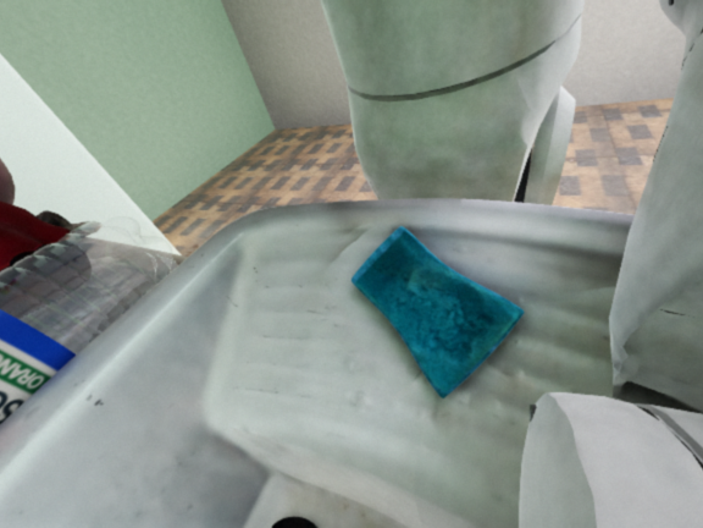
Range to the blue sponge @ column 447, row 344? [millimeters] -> Maybe 196mm.
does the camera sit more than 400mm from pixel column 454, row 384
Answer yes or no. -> no
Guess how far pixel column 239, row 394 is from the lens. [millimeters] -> I'd say 276mm.
